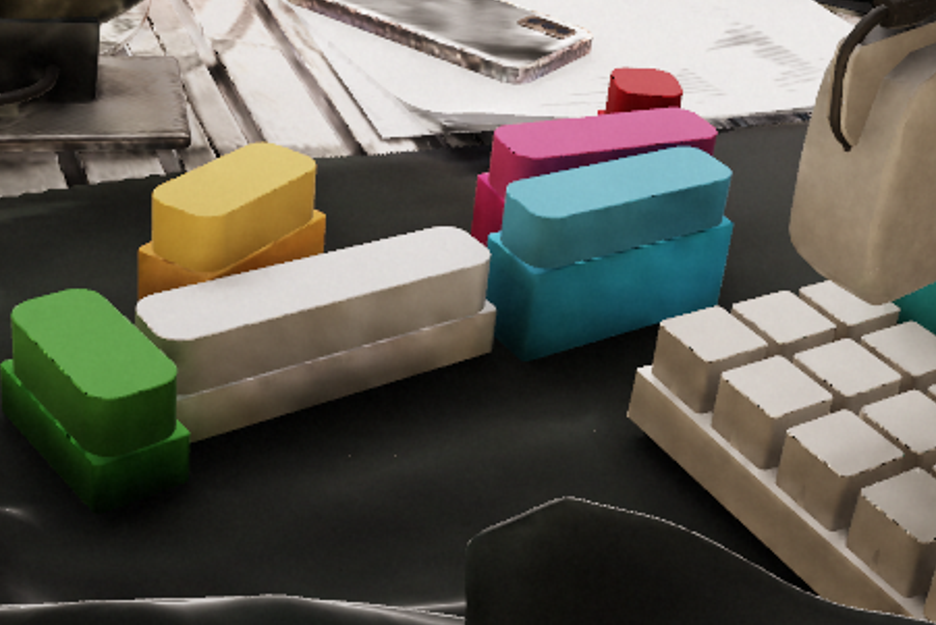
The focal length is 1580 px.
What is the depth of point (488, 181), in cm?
60.6
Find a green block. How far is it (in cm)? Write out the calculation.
Pixel: (119, 408)
Edge pixels: (16, 307), (175, 485)
Apparent size = sqrt((175 - 16)^2 + (485 - 307)^2) = 239 px
Real size ≈ 7.3 cm
Depth = focal length * real size / apparent size = 1580 * 7.3 / 239 = 48.3 cm
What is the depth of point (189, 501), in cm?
47.6
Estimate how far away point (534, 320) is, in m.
0.561
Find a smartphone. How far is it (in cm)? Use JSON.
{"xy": [449, 7], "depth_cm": 82.9}
